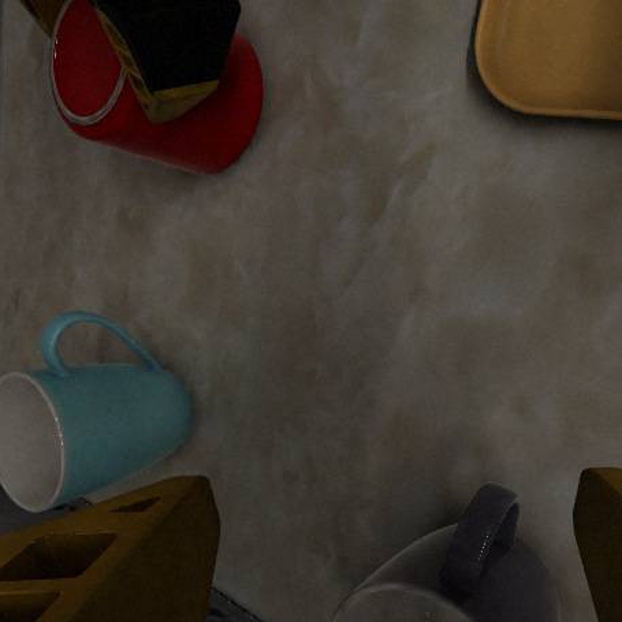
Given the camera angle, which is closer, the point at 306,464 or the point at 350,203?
the point at 350,203

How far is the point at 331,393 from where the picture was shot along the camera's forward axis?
1.085ft

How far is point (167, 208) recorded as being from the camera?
0.405m

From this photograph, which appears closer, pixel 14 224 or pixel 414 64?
pixel 414 64

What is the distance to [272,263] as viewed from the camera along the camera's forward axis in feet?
1.156

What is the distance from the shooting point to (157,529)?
0.242 feet

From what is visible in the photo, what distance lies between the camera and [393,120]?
0.300 m

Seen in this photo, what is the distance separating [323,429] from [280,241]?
0.118m

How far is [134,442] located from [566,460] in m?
0.247

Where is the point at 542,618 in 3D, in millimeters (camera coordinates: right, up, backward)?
(96, -128, -220)

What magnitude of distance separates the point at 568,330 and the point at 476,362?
0.047 metres

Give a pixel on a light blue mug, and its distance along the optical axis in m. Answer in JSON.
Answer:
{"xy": [69, 432], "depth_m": 0.312}

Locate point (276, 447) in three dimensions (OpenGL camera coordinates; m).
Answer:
(-0.022, -0.088, -0.357)

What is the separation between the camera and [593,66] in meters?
0.240

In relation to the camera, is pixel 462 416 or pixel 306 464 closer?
pixel 462 416

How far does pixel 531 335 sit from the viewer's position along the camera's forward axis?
262 mm

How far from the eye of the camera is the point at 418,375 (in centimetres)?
29.7

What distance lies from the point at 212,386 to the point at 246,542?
109 millimetres
